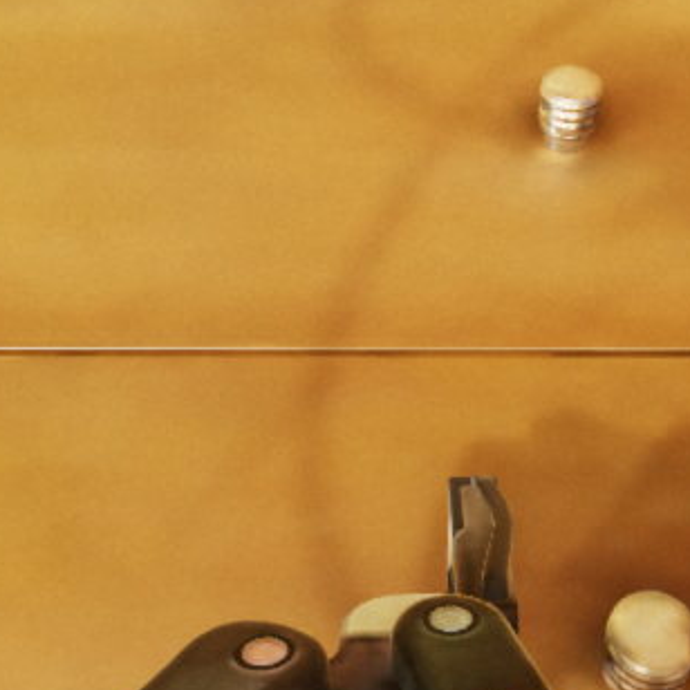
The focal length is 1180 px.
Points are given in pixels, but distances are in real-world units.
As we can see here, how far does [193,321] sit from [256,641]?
0.12 m

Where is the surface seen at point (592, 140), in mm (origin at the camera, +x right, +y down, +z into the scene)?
(55, -45, 255)

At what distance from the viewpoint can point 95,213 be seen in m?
0.24

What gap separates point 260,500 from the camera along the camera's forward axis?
7.85 inches

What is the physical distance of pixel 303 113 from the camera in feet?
0.86

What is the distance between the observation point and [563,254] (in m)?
0.23

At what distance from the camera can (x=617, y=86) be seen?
26.7 centimetres

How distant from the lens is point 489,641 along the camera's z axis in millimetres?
116

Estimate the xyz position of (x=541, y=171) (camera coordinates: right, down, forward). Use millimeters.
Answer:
(42, -37, 249)

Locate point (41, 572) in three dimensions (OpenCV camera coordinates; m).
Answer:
(-0.047, 0.035, 0.193)

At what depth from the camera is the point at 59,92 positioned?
0.887 ft

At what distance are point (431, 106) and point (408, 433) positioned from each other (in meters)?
0.09

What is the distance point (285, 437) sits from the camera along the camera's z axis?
20.7 cm

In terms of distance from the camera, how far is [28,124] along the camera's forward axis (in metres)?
0.26
